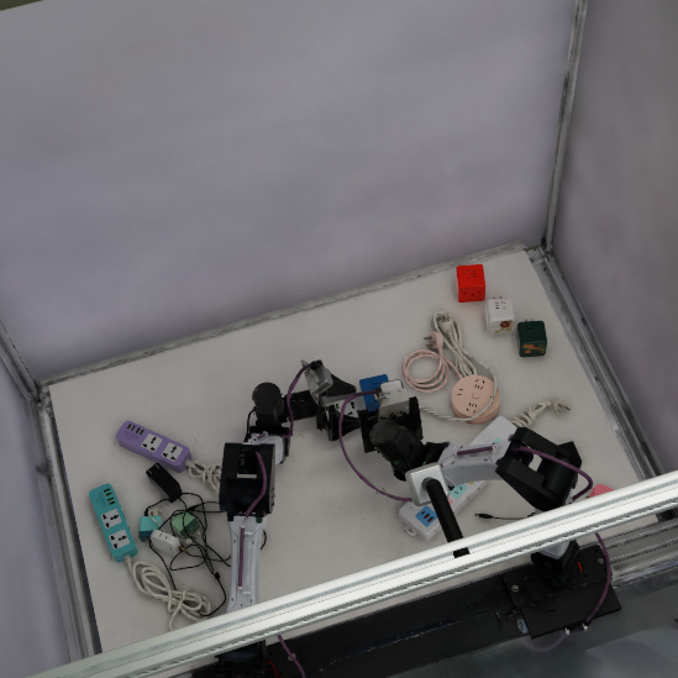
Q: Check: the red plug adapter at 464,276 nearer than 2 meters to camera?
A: no
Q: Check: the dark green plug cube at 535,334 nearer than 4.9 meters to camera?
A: yes
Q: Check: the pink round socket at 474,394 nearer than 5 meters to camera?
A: yes
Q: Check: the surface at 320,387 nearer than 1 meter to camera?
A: no
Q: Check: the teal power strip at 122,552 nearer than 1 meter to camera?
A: no
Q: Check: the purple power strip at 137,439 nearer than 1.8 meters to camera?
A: no
